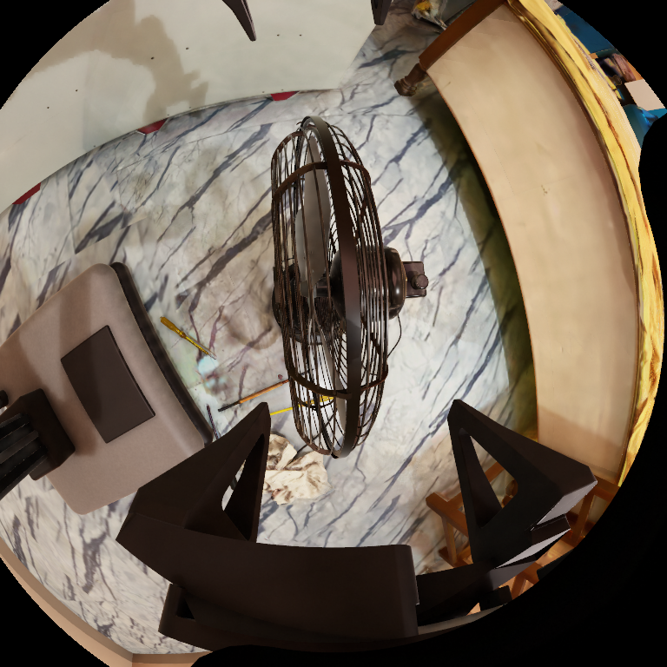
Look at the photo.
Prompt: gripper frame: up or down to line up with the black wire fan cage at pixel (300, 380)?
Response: Down

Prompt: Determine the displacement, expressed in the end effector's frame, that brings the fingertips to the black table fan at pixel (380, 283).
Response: 1.7 cm to the right, then 3.6 cm up, then 8.0 cm forward

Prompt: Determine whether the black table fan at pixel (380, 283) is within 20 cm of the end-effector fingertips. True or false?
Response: True

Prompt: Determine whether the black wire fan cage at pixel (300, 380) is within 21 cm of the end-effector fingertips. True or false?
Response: True

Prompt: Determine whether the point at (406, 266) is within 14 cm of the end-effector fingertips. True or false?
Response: False

